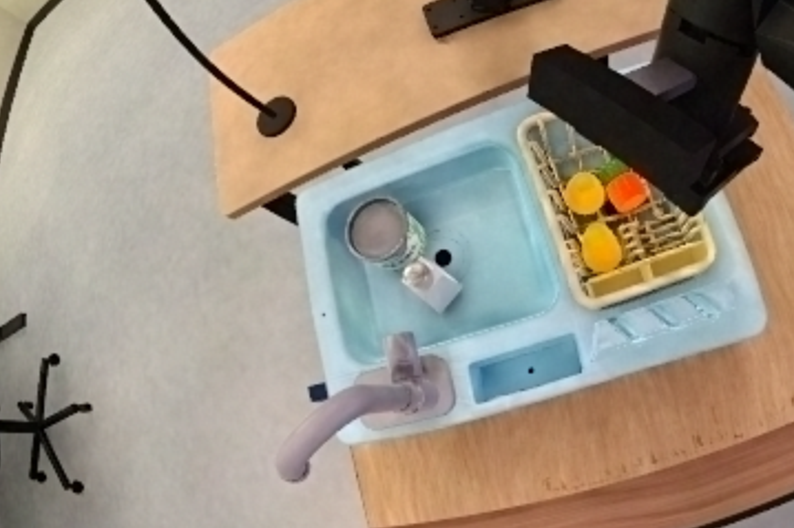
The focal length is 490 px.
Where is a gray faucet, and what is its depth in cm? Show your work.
Pixel: (403, 343)
Endpoints: (397, 333), (407, 377)
Apparent size = √((407 - 397)² + (377 - 333)²) = 45 px
Real size ≈ 3.5 cm
Depth = focal length · real size / apparent size = 490 · 3.5 / 45 = 38.1 cm
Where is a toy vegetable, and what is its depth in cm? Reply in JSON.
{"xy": [622, 182], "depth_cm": 40.1}
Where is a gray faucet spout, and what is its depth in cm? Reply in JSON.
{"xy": [317, 436], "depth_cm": 26.8}
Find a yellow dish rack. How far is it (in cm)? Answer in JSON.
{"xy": [662, 264], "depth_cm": 39.6}
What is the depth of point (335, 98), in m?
0.683
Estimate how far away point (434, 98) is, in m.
0.623
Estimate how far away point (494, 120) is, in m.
0.443
